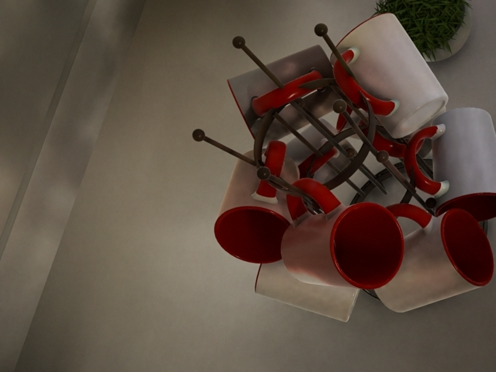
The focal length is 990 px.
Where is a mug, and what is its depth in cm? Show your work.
Location: (428, 276)
Edges: (431, 303), (440, 215)
Size in the image = √((440 - 431)² + (303 - 215)²) = 88 px
Physical size ≈ 9.8 cm
Depth = focal length · physical size / size in the image = 990 · 9.8 / 88 = 110.2 cm
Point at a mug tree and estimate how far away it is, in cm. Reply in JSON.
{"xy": [263, 129], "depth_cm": 102.2}
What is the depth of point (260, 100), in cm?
102.6
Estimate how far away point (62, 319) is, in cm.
147.1
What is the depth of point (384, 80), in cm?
99.8
